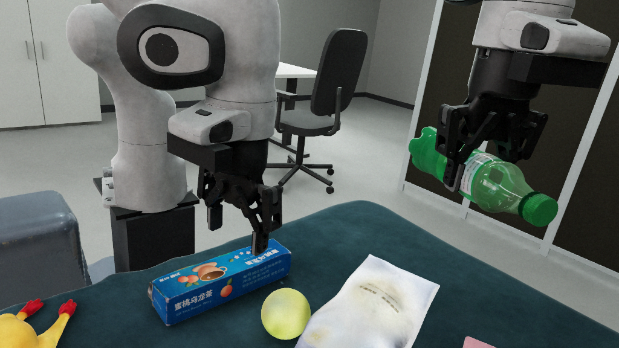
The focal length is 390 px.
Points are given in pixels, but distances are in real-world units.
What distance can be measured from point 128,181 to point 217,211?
30.1cm

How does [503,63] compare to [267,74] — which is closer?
[503,63]

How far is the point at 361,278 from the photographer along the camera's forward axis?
1.598 ft

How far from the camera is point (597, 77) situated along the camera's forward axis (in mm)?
380

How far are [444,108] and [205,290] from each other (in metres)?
0.394

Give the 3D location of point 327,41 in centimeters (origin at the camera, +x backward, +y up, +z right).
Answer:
(-227.0, 77.5, 10.4)

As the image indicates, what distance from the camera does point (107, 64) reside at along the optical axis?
0.658 m

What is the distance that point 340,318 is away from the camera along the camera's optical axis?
1.379 feet

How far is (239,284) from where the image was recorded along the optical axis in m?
0.580

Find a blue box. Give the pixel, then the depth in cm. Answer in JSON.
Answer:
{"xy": [241, 272], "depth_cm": 57.4}

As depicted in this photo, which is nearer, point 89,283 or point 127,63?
point 127,63

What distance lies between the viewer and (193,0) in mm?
409

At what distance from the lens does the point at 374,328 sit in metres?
0.412

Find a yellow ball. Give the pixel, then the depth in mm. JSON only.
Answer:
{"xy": [289, 306], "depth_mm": 500}

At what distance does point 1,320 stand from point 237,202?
28.2 centimetres

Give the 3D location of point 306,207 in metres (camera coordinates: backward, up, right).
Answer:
(-2.548, -0.220, -0.018)

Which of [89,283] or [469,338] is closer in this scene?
[469,338]

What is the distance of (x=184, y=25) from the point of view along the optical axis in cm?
39.5

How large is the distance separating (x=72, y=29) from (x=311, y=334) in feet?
1.947
